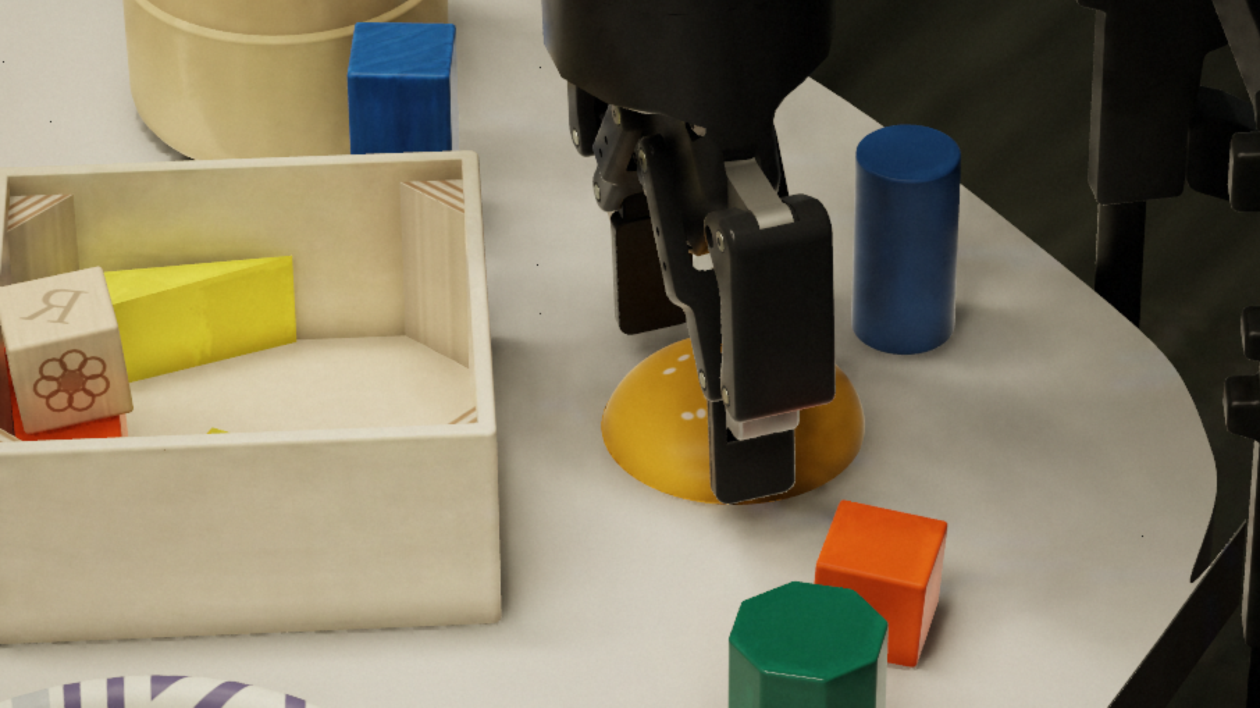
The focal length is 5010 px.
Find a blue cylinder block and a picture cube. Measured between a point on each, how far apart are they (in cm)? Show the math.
Blue cylinder block: pixel (889, 291), depth ≈ 138.3 cm
Picture cube: pixel (91, 367), depth ≈ 128.0 cm
Difference across the image ≈ 20.9 cm
Depth difference = 138.3 − 128.0 = 10.3 cm
Straight-line distance = √(difference across the image² + depth difference²) = √(20.9² + 10.3²) = 23.3 cm
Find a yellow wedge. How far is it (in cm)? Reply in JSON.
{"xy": [162, 301], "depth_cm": 136.6}
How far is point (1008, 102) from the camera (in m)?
2.884
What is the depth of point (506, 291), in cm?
142.0
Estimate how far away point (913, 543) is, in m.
1.280
